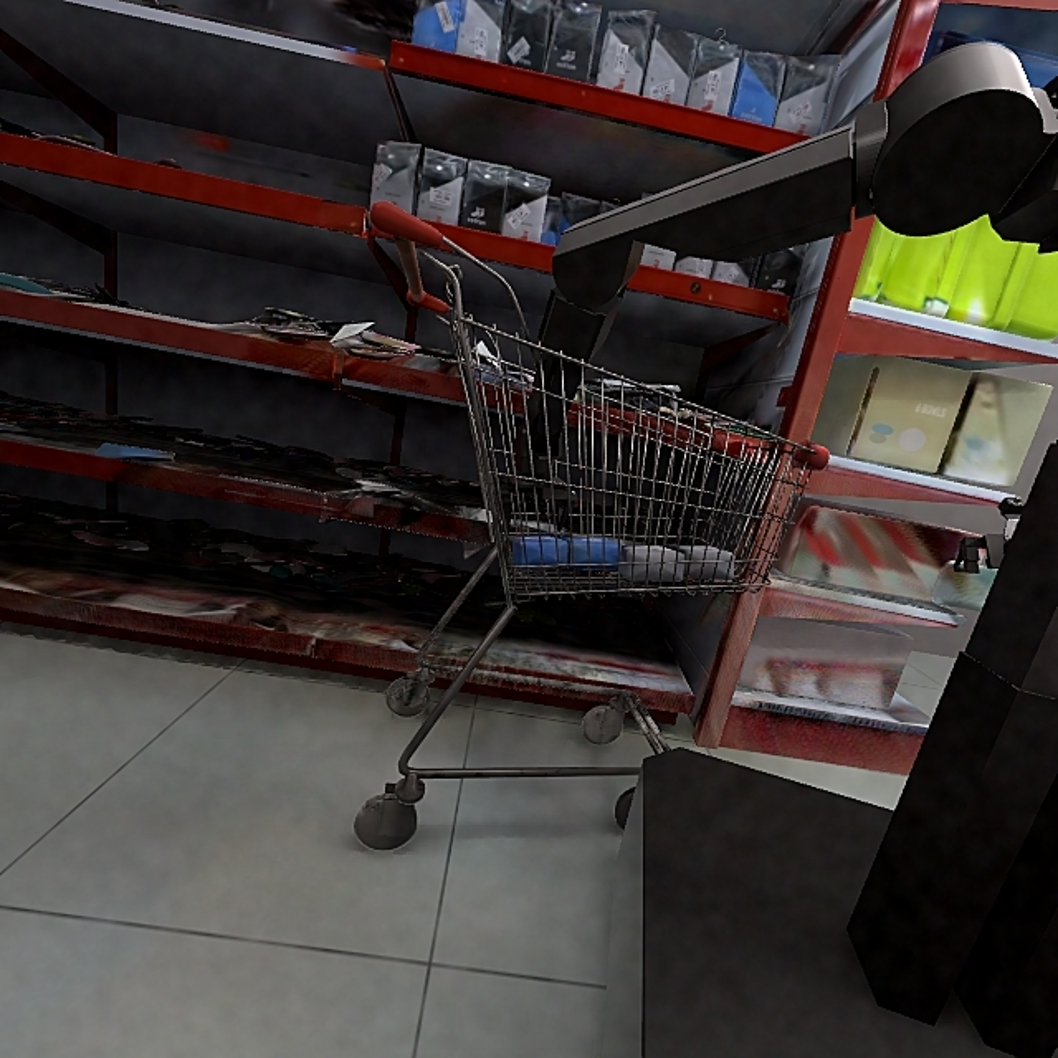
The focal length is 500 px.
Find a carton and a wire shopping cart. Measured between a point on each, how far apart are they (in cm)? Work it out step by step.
Carton: at (999, 410), depth ≈ 113.4 cm
Wire shopping cart: at (394, 810), depth ≈ 78.8 cm
Difference in the image plane ≈ 147.7 cm
Depth difference = 113.4 − 78.8 = 34.6 cm
Straight-line distance = √(difference in the image plane² + depth difference²) = √(147.7² + 34.6²) = 151.7 cm
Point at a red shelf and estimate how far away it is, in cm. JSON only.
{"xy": [209, 214], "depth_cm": 114.7}
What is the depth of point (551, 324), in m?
0.714
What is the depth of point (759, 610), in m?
1.198
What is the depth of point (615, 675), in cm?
128.1
